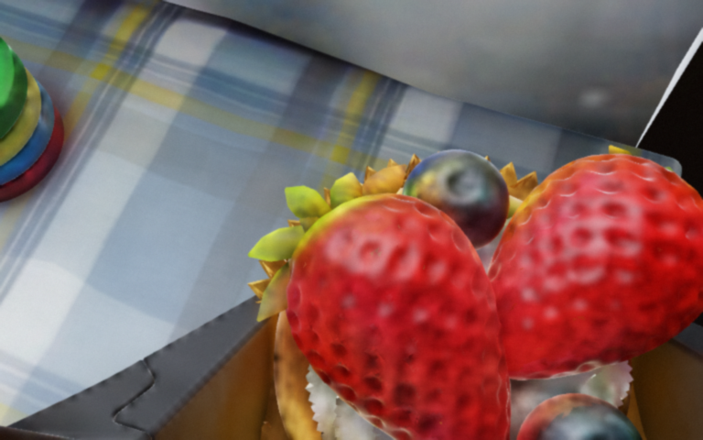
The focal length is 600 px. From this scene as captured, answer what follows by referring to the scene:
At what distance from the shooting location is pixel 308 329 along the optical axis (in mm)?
67

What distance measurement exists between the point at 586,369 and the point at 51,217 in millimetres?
175

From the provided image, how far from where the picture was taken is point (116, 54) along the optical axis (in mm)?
217

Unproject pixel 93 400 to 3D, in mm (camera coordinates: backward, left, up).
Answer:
(-65, 28, -19)

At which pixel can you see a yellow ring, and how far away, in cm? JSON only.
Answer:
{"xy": [14, 137], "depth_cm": 17.9}

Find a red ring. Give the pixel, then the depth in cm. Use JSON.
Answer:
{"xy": [39, 174], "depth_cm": 19.6}

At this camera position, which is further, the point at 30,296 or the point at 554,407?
the point at 30,296

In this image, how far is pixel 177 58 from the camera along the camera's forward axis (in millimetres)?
215

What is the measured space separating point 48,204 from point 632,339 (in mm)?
183

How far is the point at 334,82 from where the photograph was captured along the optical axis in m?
0.21

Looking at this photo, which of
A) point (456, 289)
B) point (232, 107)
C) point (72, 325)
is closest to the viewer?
point (456, 289)

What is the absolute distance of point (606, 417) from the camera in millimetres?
68

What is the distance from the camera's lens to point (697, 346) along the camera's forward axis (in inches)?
3.19

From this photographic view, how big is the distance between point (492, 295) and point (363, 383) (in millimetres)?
18

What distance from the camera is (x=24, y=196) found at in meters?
0.20

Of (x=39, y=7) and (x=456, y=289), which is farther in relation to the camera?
(x=39, y=7)

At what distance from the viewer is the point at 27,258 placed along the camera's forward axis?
0.19 metres

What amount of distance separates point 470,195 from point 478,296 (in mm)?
15

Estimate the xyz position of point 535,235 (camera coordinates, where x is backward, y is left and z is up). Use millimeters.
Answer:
(-72, -22, -2)
